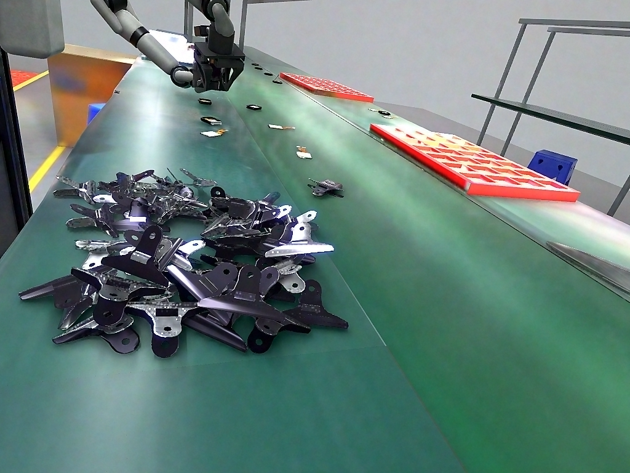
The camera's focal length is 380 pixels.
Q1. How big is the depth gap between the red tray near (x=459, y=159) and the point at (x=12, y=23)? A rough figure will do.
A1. The red tray near (x=459, y=159) is farther by 27 centimeters.

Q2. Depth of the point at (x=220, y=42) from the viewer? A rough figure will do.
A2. The camera is 85 centimeters from the point at (x=220, y=42).

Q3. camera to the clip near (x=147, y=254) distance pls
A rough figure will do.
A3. It's about 34 centimeters away.

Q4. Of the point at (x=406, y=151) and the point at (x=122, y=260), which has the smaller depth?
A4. It's the point at (x=122, y=260).

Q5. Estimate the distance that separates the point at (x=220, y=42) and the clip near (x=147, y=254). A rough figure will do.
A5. 69 centimeters

